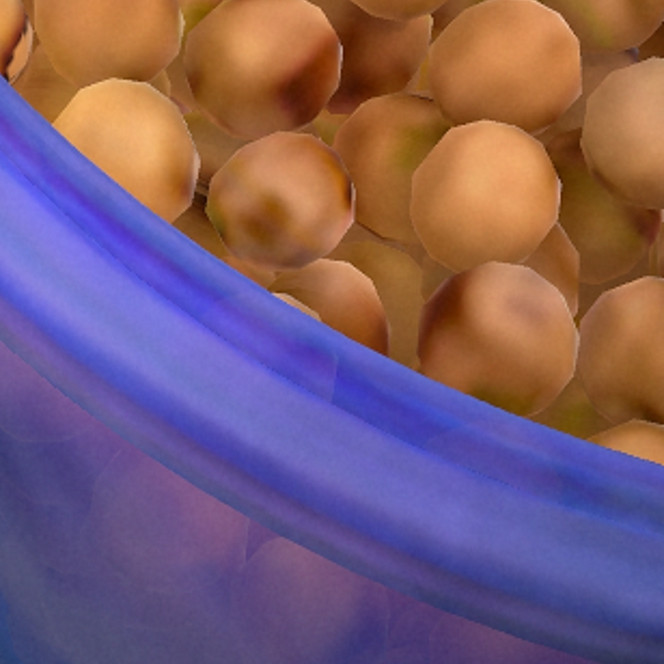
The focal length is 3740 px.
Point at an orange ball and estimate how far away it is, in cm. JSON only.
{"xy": [505, 173], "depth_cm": 40.5}
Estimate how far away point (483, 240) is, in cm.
40.5
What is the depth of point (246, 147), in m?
0.407
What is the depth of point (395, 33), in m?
0.430
